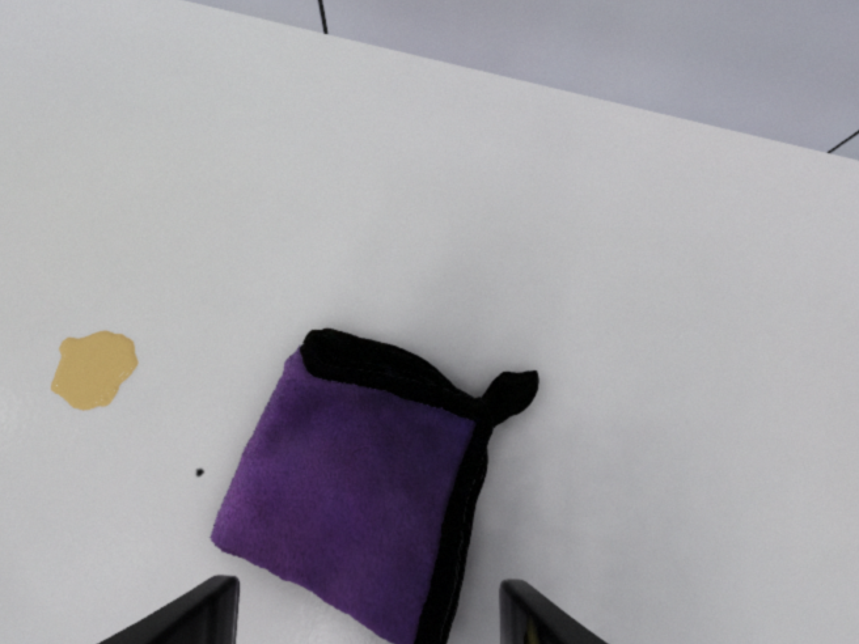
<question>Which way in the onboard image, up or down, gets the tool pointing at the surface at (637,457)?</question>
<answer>Up</answer>
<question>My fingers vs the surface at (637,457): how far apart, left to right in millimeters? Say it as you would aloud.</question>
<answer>Right one hundred twenty-seven millimetres</answer>
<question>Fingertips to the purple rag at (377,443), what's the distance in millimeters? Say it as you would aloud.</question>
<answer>Seventy-nine millimetres</answer>
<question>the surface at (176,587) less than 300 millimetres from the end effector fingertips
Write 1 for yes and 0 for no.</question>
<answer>1</answer>
